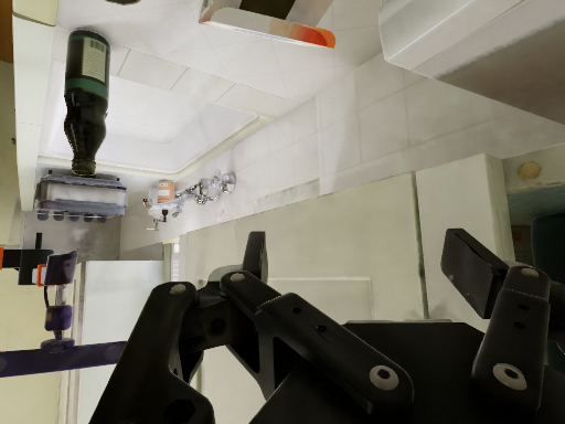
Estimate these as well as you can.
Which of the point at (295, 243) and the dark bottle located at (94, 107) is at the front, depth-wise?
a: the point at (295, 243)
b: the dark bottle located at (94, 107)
a
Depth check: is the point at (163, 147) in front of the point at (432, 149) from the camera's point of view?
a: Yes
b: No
b
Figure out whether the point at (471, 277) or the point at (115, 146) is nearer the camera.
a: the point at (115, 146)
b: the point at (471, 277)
b
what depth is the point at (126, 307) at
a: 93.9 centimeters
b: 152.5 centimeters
b
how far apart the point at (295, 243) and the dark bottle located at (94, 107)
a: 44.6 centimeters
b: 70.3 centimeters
a
